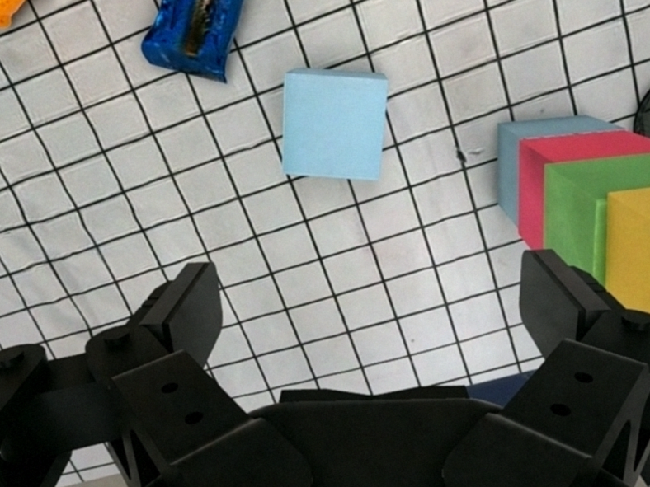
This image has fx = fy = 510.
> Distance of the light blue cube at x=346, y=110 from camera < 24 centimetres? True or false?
false
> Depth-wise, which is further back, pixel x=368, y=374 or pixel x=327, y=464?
pixel x=368, y=374
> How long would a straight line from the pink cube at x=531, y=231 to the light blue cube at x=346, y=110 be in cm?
14.9
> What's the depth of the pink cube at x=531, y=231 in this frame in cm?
34.0
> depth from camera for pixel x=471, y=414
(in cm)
7.8
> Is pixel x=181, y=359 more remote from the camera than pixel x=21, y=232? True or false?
false
